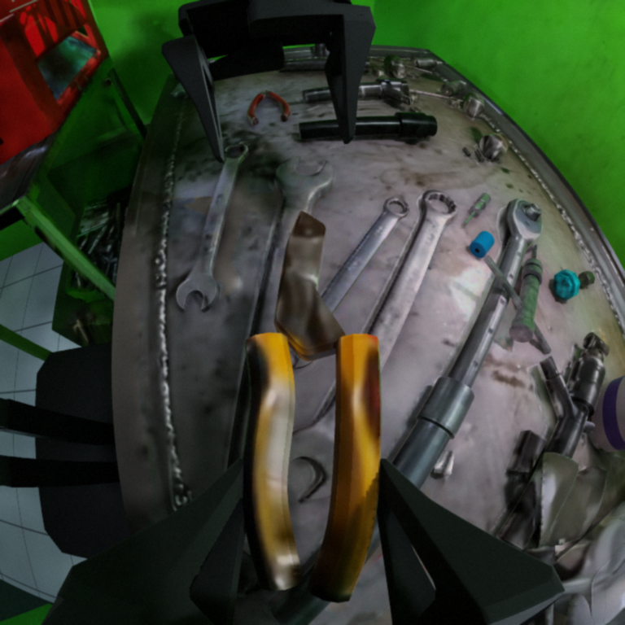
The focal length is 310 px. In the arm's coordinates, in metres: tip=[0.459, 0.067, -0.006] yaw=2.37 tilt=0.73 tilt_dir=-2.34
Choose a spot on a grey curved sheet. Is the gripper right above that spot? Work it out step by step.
Grey curved sheet: at (569, 496)
Going straight down, the gripper lands at: (312, 459)
Offset right in the image ≈ 0.189 m
Offset up in the image ≈ -0.055 m
Image right, in the arm's axes = (cos(yaw), sin(yaw)) = (cos(2.37), sin(2.37)) = (-0.717, 0.697)
Image up, in the arm's axes = (-sin(yaw), cos(yaw)) = (-0.697, -0.717)
Move = offset right × image right + offset up × image up = 0.189 × (-0.717, 0.697) + (-0.055) × (-0.697, -0.717) = (-0.097, 0.171) m
New position = tip + move = (0.459, 0.067) + (-0.097, 0.171) = (0.362, 0.238) m
Distance to move = √((-0.097)² + 0.171²) = 0.197 m
Lined up (within 0.02 m)? 0.197 ≥ 0.02, so no
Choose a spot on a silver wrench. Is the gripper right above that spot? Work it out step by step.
Silver wrench: at (395, 300)
Going straight down, the gripper lands at: (312, 459)
Offset right in the image ≈ 0.061 m
Offset up in the image ≈ 0.109 m
Image right, in the arm's axes = (cos(yaw), sin(yaw)) = (cos(2.37), sin(2.37)) = (-0.717, 0.697)
Image up, in the arm's axes = (-sin(yaw), cos(yaw)) = (-0.697, -0.717)
Move = offset right × image right + offset up × image up = 0.061 × (-0.717, 0.697) + 0.109 × (-0.697, -0.717) = (-0.120, -0.036) m
New position = tip + move = (0.459, 0.067) + (-0.120, -0.036) = (0.339, 0.031) m
Distance to move = √((-0.120)² + (-0.036)²) = 0.125 m
Lined up (within 0.02 m)? 0.125 ≥ 0.02, so no
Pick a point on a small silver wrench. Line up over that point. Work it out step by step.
Small silver wrench: at (204, 254)
Going straight down, the gripper lands at: (312, 459)
Offset right in the image ≈ -0.088 m
Offset up in the image ≈ 0.153 m
Image right, in the arm's axes = (cos(yaw), sin(yaw)) = (cos(2.37), sin(2.37)) = (-0.717, 0.697)
Image up, in the arm's axes = (-sin(yaw), cos(yaw)) = (-0.697, -0.717)
Move = offset right × image right + offset up × image up = -0.088 × (-0.717, 0.697) + 0.153 × (-0.697, -0.717) = (-0.044, -0.171) m
New position = tip + move = (0.459, 0.067) + (-0.044, -0.171) = (0.415, -0.104) m
Distance to move = √((-0.044)² + (-0.171)²) = 0.177 m
Lined up to begin with (within 0.02 m)? 0.177 ≥ 0.02, so no
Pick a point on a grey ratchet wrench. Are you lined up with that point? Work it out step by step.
Grey ratchet wrench: at (430, 433)
Going straight down, the gripper lands at: (312, 459)
Offset right in the image ≈ 0.071 m
Offset up in the image ≈ 0.013 m
Image right, in the arm's axes = (cos(yaw), sin(yaw)) = (cos(2.37), sin(2.37)) = (-0.717, 0.697)
Image up, in the arm's axes = (-sin(yaw), cos(yaw)) = (-0.697, -0.717)
Move = offset right × image right + offset up × image up = 0.071 × (-0.717, 0.697) + 0.013 × (-0.697, -0.717) = (-0.060, 0.040) m
New position = tip + move = (0.459, 0.067) + (-0.060, 0.040) = (0.399, 0.107) m
Distance to move = √((-0.060)² + 0.040²) = 0.072 m
Lined up (within 0.02 m)? 0.072 ≥ 0.02, so no
